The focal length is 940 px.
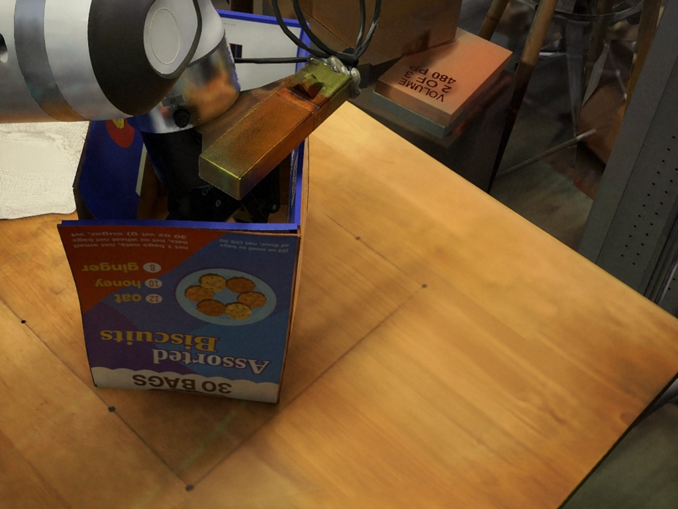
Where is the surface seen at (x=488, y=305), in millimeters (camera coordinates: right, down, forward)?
(144, 49, 904)

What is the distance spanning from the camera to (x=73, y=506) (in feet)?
2.404

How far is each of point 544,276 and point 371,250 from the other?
17.4cm

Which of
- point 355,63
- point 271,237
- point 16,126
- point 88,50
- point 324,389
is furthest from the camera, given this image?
point 16,126

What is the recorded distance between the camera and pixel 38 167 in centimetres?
97.5

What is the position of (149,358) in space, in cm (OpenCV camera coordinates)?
(-15.6, 8.5, 77.2)

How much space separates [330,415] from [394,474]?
0.249 feet

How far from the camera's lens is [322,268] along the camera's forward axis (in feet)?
3.016

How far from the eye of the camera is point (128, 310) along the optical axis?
2.350 ft

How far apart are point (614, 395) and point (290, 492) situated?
0.307 m

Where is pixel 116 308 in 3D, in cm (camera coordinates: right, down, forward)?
(-16.9, 4.1, 71.3)

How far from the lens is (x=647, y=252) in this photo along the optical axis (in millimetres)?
1660

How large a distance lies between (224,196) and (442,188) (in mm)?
338

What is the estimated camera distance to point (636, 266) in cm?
169.6

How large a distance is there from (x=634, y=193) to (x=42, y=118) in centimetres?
125.8

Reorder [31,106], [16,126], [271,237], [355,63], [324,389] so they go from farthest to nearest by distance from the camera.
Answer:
1. [16,126]
2. [324,389]
3. [355,63]
4. [271,237]
5. [31,106]

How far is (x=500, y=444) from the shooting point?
800 mm

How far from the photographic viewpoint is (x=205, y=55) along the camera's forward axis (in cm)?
63.7

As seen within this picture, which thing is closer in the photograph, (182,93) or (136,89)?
(136,89)

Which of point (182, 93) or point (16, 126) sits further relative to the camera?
point (16, 126)

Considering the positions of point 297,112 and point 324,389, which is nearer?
point 297,112

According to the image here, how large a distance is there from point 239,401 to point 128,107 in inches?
13.40

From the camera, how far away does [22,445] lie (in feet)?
2.508
